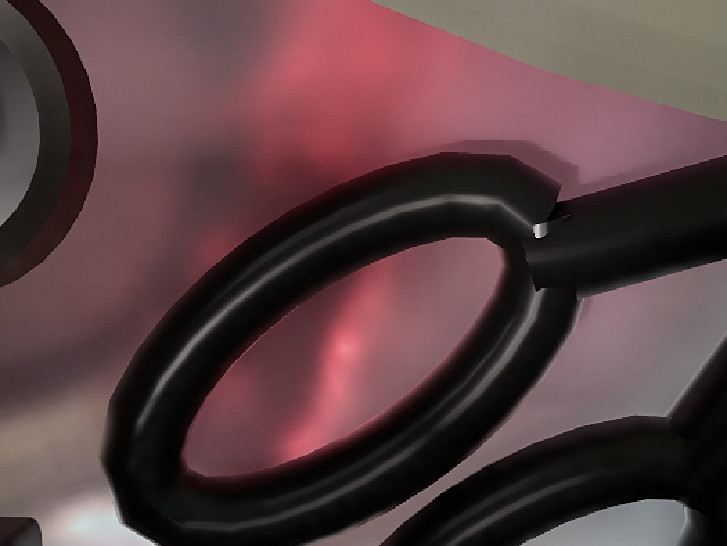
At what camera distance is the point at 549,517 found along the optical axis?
0.389 feet

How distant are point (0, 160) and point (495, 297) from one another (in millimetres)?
60

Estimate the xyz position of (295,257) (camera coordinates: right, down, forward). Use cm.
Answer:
(-0.8, -0.2, 11.5)

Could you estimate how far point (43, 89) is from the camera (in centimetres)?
12.0

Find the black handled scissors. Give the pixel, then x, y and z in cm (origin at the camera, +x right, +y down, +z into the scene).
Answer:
[701,221], at (3.7, -0.6, 11.2)

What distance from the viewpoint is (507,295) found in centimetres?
11.6

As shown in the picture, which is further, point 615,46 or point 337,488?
point 337,488

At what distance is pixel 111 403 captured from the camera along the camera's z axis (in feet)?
0.397

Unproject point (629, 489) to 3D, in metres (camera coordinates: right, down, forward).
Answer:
(0.030, 0.025, 0.118)

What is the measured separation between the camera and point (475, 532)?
11.9 cm

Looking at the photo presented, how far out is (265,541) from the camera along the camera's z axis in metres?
0.120

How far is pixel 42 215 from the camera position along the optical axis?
0.122 meters

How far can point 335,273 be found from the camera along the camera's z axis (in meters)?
0.117

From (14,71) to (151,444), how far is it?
0.046 m

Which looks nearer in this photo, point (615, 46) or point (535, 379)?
point (615, 46)

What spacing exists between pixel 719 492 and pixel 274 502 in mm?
50
